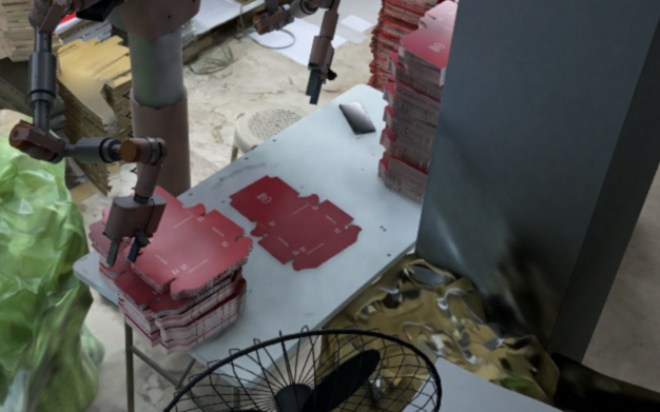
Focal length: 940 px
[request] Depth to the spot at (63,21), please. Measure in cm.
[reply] 390
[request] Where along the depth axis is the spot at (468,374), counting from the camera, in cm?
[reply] 199
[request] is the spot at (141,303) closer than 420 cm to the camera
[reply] yes
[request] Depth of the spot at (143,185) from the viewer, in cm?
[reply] 215
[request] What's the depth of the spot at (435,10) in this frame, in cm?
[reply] 269
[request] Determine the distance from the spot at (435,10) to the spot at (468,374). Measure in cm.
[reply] 115
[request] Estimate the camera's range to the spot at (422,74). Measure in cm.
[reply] 253
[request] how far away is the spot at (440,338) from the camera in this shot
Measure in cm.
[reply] 246
